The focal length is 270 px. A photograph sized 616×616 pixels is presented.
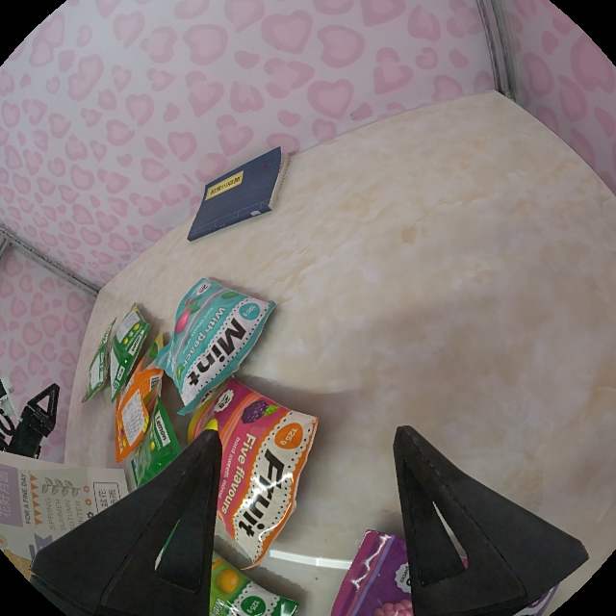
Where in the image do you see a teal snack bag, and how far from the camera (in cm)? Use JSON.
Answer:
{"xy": [206, 362], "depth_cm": 23.0}

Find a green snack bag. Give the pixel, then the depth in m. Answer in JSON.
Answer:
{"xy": [130, 347], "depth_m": 0.339}

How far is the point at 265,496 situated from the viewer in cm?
14.9

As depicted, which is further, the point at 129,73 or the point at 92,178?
the point at 92,178

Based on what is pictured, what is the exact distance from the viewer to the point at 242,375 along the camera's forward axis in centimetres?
25.0

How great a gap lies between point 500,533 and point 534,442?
0.14m

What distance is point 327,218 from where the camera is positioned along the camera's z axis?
0.28 metres

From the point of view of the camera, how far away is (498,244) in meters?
0.18

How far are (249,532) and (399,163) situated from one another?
384 mm

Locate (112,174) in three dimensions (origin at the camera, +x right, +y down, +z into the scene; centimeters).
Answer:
(-40.3, -27.5, 40.4)

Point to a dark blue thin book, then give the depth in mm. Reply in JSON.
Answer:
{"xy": [235, 196], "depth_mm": 394}

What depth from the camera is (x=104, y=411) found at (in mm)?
376

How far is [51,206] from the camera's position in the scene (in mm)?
423

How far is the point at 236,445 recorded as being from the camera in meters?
0.17

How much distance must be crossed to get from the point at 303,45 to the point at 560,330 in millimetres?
446

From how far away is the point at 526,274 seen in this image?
157mm

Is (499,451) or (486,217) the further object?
(486,217)

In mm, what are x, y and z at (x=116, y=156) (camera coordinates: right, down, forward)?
(-371, -295, 372)

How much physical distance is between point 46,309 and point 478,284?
102.2 centimetres

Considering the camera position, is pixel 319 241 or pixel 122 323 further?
pixel 122 323
